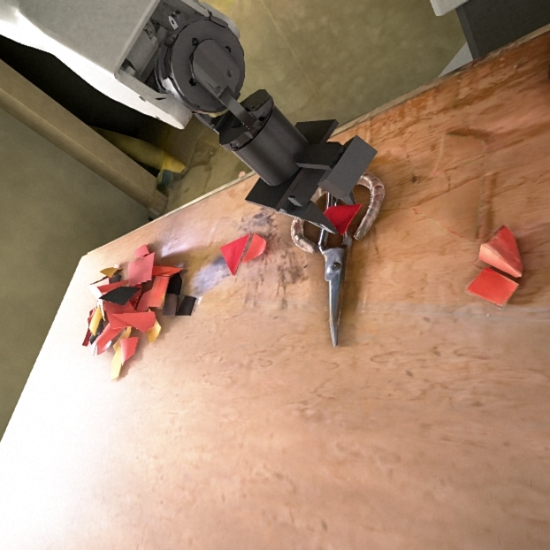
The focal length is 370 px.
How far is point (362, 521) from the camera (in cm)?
31.2
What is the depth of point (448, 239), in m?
0.372
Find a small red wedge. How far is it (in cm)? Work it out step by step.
Position in the image: (501, 248)
Edge pixels: (497, 267), (513, 235)
Apparent span = √((513 − 497)² + (267 − 235)²) = 36 px
Physical span ≈ 3.3 cm
Distance = focal length × physical span / apparent span = 370 × 3.3 / 36 = 33.9 cm
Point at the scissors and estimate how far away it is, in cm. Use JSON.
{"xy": [334, 263], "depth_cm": 43.9}
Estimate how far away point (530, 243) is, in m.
0.320
